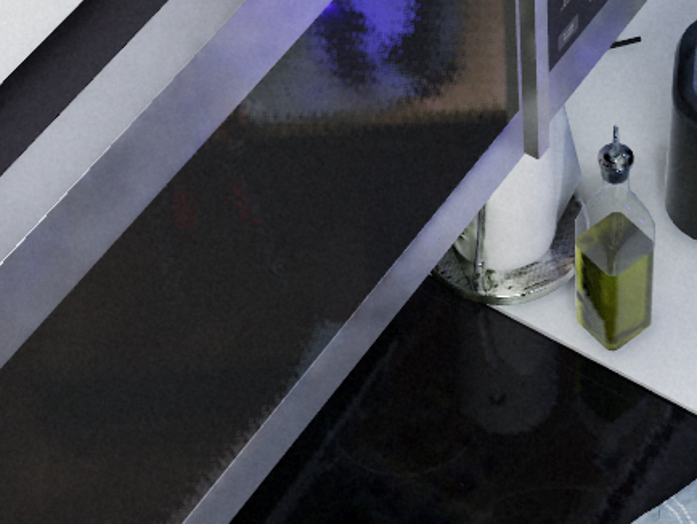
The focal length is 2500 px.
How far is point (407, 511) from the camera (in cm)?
226.6
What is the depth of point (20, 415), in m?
1.325
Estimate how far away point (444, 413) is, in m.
2.327
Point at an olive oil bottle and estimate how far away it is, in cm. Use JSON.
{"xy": [623, 274], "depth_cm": 227.1}
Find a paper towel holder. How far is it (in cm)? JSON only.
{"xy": [505, 286], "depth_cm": 239.5}
